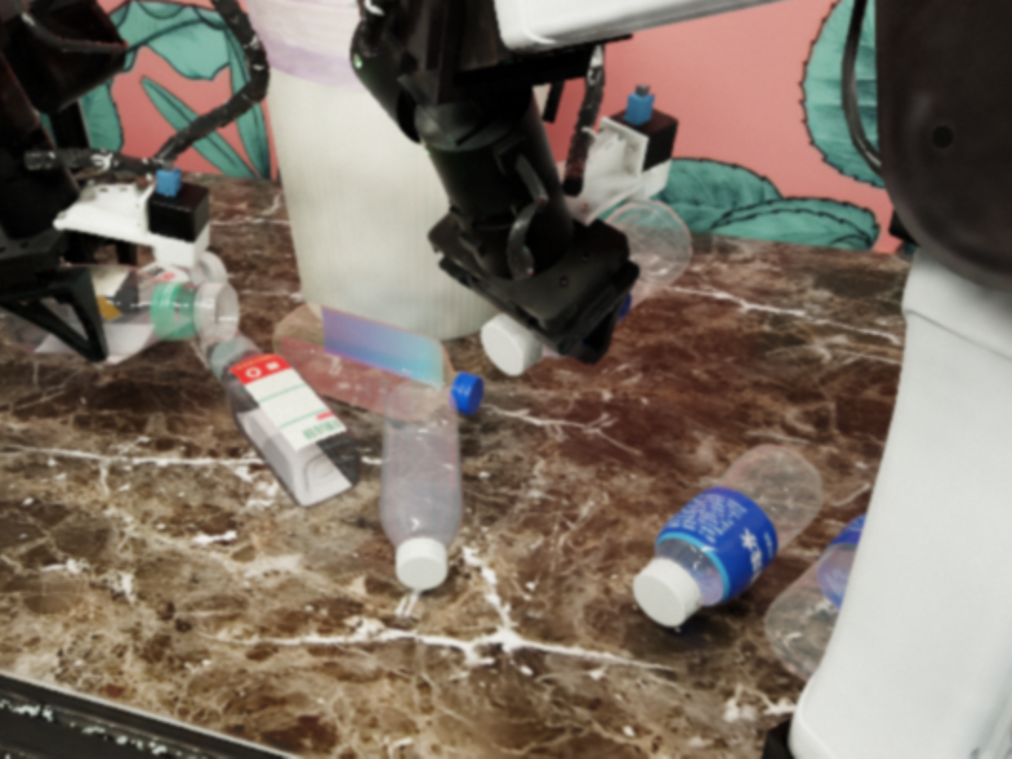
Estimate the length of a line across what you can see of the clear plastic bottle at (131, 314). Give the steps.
Actual size ≈ 6.2 cm
Edge pixels: (131, 266), (131, 355)
Size in pixels = 355 − 266 = 89 px
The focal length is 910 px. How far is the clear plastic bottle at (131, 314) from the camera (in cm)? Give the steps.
Distance = focal length × actual size ÷ size in pixels = 910 × 6.2 ÷ 89 = 63.4 cm
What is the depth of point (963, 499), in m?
0.24
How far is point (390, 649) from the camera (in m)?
0.56
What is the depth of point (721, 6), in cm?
27.7
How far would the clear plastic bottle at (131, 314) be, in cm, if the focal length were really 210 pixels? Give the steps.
Distance = focal length × actual size ÷ size in pixels = 210 × 6.2 ÷ 89 = 14.6 cm
